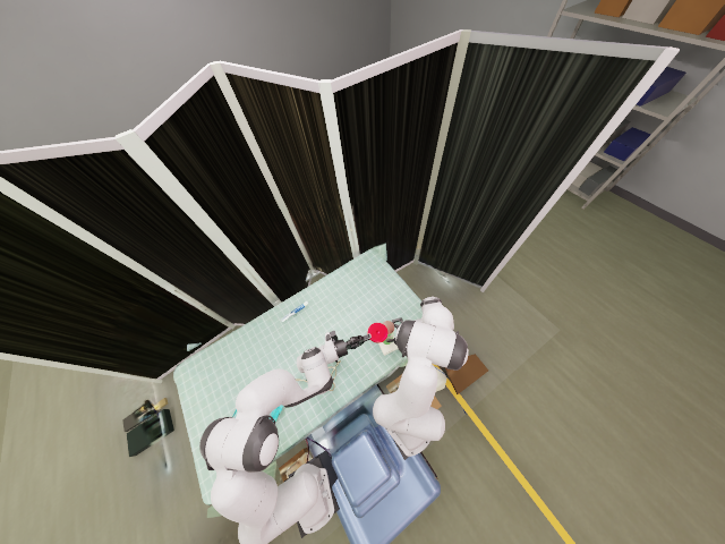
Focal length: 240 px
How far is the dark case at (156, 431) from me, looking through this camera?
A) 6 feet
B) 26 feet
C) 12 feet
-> A
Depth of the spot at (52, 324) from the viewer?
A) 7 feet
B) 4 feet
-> B
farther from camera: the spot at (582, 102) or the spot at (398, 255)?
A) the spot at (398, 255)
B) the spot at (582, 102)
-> A
